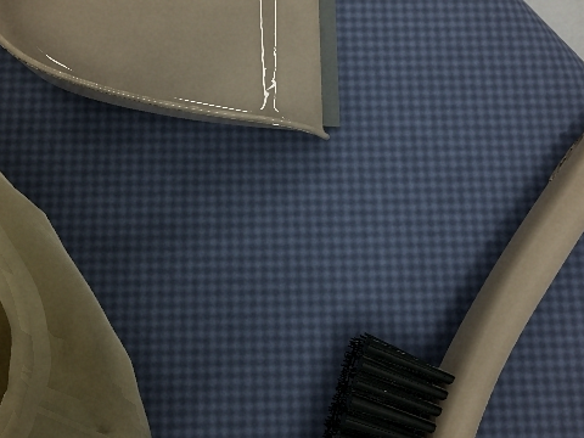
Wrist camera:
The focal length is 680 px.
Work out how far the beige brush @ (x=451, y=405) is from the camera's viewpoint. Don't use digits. Eleven inches.
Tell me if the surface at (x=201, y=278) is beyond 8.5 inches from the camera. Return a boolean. True
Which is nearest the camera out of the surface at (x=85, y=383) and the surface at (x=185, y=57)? The surface at (x=85, y=383).
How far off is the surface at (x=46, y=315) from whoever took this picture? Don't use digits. Seven inches.
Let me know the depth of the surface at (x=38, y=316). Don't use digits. Seven inches.
